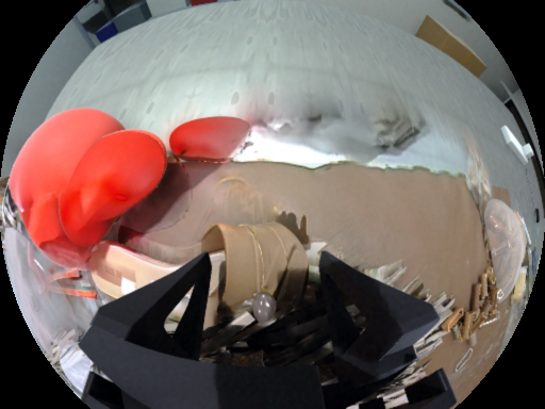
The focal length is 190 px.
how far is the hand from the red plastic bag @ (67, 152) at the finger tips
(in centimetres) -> around 19.9cm
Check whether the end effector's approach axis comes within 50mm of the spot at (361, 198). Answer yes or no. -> no
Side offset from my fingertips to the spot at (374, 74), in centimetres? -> right by 16.8cm
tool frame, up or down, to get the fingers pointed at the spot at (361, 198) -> up
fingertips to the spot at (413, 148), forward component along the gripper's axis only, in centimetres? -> around 10.0cm
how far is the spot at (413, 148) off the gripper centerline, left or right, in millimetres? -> right by 182mm
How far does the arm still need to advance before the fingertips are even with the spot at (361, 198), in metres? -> around 0.057m
